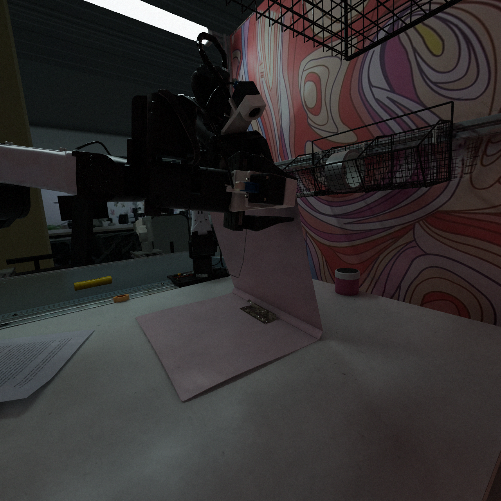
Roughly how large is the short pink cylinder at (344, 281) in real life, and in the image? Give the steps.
Physical span ≈ 5.8 cm
Opposite edges: (335, 281), (359, 281)
Span in pixels = 359 − 335 = 24 px
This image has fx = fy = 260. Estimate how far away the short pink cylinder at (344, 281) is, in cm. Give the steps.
Depth = focal length × physical span / span in pixels = 260 × 5.8 / 24 = 62.8 cm
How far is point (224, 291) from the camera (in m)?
0.72
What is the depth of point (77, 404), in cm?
32.3
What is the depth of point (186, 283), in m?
0.80
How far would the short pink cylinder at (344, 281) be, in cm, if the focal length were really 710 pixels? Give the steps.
Depth = focal length × physical span / span in pixels = 710 × 5.8 / 24 = 171.6 cm
